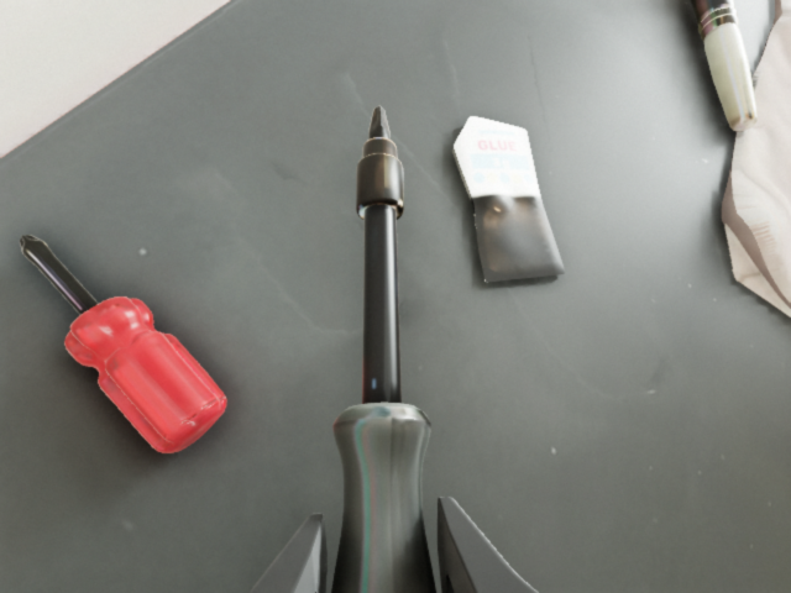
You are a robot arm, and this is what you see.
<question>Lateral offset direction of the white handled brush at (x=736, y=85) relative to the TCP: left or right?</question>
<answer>Right.</answer>
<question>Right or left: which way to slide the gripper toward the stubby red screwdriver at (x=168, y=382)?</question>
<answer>For the stubby red screwdriver at (x=168, y=382), it's left.</answer>
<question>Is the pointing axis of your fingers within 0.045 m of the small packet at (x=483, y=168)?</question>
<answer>No</answer>
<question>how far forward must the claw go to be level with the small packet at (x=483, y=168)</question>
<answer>Something like 128 mm.</answer>
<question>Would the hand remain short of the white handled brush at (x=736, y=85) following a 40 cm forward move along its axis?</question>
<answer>No</answer>
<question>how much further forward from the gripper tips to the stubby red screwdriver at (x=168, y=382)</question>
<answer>About 40 mm, forward only.</answer>
